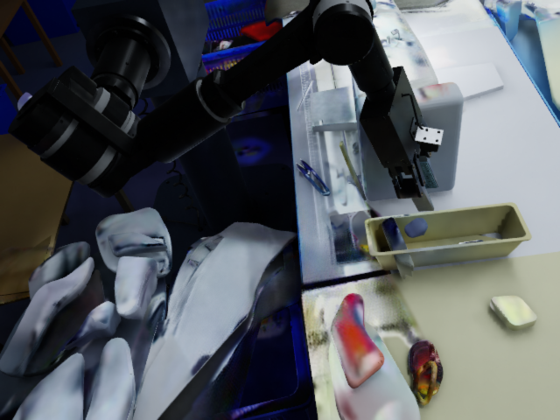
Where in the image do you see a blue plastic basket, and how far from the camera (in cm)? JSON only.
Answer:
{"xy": [228, 6], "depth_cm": 211.4}

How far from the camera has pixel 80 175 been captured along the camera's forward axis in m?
0.684

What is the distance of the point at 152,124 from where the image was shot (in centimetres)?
65.4

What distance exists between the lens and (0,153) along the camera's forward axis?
1897mm

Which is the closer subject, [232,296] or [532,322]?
[532,322]

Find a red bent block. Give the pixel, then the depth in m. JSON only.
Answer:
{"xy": [348, 336], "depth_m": 0.800}

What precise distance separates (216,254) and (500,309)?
23.83 inches

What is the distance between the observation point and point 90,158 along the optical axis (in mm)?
674

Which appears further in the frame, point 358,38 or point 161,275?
point 161,275

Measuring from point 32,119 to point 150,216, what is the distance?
0.636m

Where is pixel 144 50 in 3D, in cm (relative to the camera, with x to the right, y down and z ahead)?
(-26.6, -31.4, 104.8)

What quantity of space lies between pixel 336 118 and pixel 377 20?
235 mm

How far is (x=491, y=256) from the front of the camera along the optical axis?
89.4 centimetres

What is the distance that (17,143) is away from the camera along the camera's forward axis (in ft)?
6.309

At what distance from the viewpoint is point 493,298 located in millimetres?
823

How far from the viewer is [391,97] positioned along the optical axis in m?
0.663

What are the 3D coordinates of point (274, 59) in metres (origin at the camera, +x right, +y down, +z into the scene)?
(-0.006, -0.166, 0.588)

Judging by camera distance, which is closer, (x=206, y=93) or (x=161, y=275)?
(x=206, y=93)

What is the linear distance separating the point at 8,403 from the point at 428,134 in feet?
3.097
